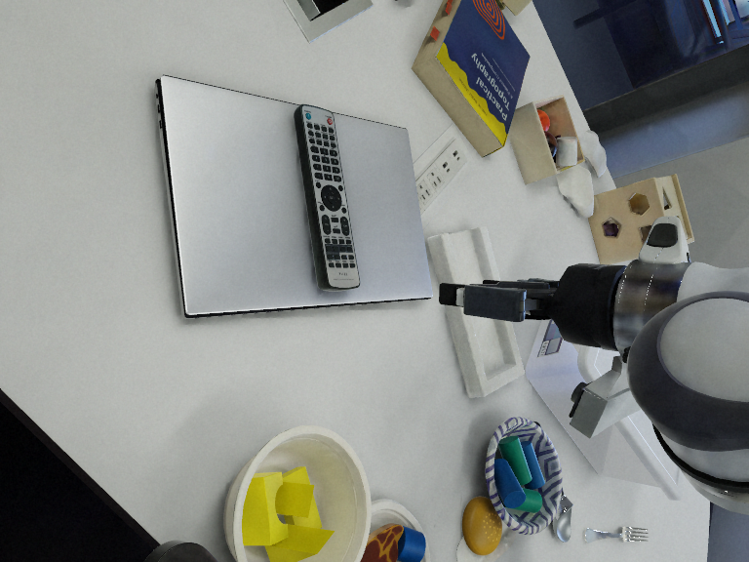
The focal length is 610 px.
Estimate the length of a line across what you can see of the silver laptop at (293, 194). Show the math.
True size ≈ 22.8 cm
Edge pixels: (285, 101), (303, 309)
Size in pixels = √((303 − 285)² + (309 − 101)²) = 209 px
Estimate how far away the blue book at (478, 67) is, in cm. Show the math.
True size ≈ 19.7 cm
Edge pixels: (436, 13), (514, 112)
Size in pixels = √((514 − 436)² + (112 − 13)²) = 126 px
Depth = focal length × true size ÷ size in pixels = 610 × 19.7 ÷ 126 = 95.4 cm
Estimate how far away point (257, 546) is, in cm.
56.9
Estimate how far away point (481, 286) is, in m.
0.555
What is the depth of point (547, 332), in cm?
97.2
